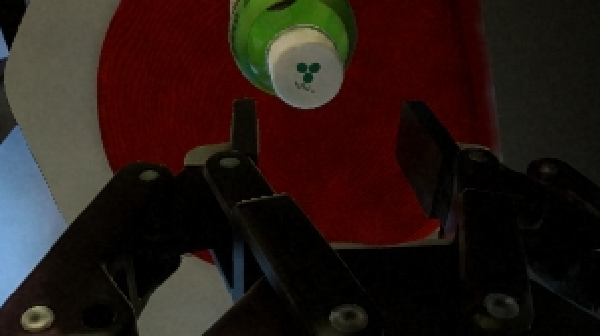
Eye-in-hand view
Query: Edge to edge, how wide is the white bottle cap, in m?
Result: Approx. 0.030 meters.
Query: Say the depth of the white bottle cap. Measure in m.
Result: Approx. 0.214 meters.
